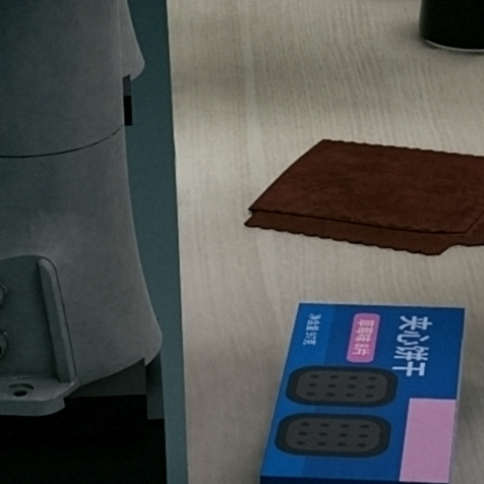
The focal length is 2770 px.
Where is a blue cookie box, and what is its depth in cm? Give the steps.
Location: (366, 468)
Endpoints: (271, 424), (456, 433)
Size in pixels = sqrt((456 - 271)^2 + (433 - 424)^2) = 185 px
True size: about 9.8 cm
Distance from the camera = focal length * true size / size in pixels = 2770 * 9.8 / 185 = 146.7 cm
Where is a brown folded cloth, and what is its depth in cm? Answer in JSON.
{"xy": [413, 244], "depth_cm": 179.5}
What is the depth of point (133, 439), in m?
1.586
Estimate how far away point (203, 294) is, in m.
1.738
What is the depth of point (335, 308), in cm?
160.1
